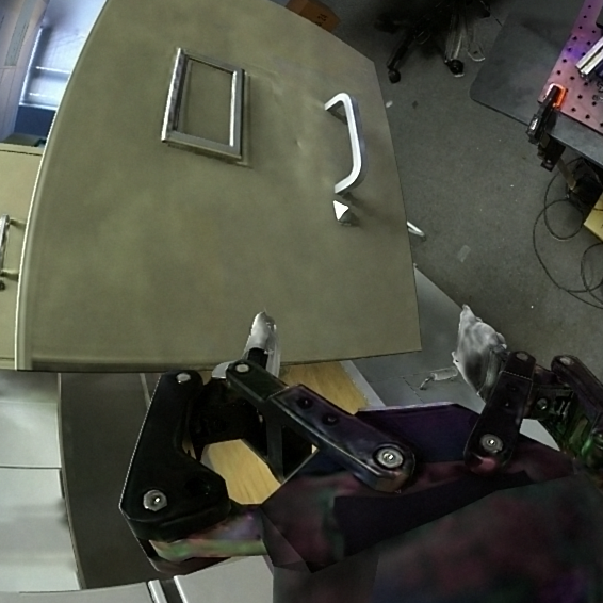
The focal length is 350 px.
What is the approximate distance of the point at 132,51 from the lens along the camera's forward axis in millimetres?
176

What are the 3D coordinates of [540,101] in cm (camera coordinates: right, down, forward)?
(36.4, -29.8, 38.9)

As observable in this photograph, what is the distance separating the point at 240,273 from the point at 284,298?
0.113 feet

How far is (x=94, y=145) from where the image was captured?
15.8 centimetres

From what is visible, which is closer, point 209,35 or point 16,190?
point 209,35

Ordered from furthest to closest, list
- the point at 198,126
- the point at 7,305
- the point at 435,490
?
the point at 7,305 → the point at 198,126 → the point at 435,490

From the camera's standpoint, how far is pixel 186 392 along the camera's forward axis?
0.098 metres

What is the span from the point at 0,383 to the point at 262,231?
47.90 inches

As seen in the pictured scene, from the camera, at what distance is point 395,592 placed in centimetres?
3.2

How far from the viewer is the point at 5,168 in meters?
0.423

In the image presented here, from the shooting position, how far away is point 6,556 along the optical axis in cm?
48.3

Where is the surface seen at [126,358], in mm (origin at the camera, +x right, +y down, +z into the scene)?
(-86, 29, 158)

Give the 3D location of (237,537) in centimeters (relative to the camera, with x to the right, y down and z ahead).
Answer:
(-1.3, 5.0, 6.3)

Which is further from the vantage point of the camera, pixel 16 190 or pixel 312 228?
pixel 16 190

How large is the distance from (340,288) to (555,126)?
0.450 meters

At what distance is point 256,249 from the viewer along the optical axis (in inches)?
8.58

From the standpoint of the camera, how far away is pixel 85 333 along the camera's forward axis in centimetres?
14.7

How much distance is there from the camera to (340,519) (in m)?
0.062

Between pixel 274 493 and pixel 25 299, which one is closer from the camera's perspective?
pixel 274 493

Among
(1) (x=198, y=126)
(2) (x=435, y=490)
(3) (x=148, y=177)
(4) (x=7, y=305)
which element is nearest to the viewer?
(2) (x=435, y=490)

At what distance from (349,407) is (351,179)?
0.399m

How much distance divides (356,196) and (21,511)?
1.056 m

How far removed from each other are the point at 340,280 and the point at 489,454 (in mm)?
198
